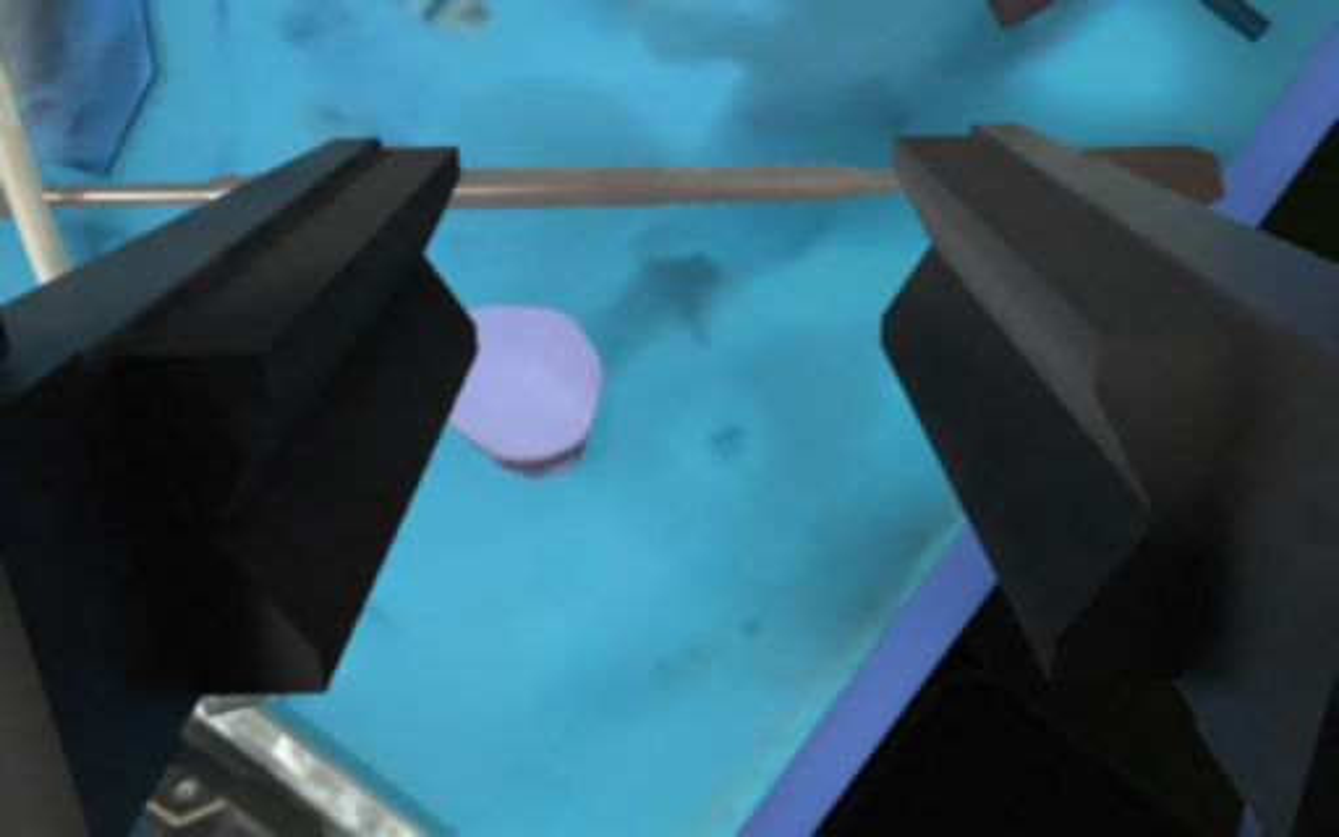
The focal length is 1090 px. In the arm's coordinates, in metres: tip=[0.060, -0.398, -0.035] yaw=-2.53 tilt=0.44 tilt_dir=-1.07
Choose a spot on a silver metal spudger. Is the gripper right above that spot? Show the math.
Silver metal spudger: pixel (574, 179)
Spot straight below the gripper: (666, 281)
Gap right in the image ≈ -0.011 m
Gap up in the image ≈ 0.012 m
Image right, in the arm's axes = (cos(yaw), sin(yaw)) = (cos(-2.53), sin(-2.53)) = (-0.819, -0.574)
Image up, in the arm's axes = (-sin(yaw), cos(yaw)) = (0.574, -0.819)
Move = gap right × image right + gap up × image up = -0.011 × (-0.819, -0.574) + 0.012 × (0.574, -0.819) = (0.016, -0.004) m
Goal = tip + move = (0.060, -0.398) + (0.016, -0.004) = (0.076, -0.402) m
Distance to move = √(0.016² + (-0.004)²) = 0.016 m
Lined up (within 0.02 m)? 0.016 < 0.02, so yes
